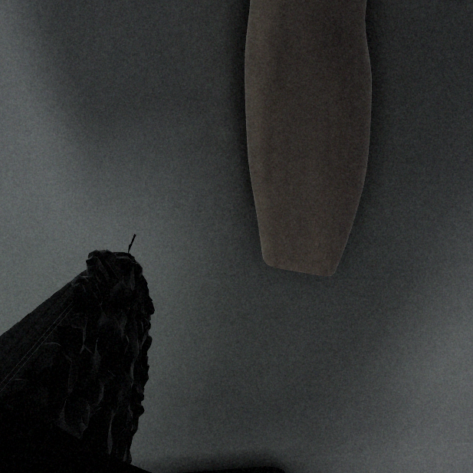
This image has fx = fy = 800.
**From fingertips to the point at (418,324), what's the distance? Answer in a sentence.**
The point at (418,324) is located 4.4 in from the end effector's fingertips.

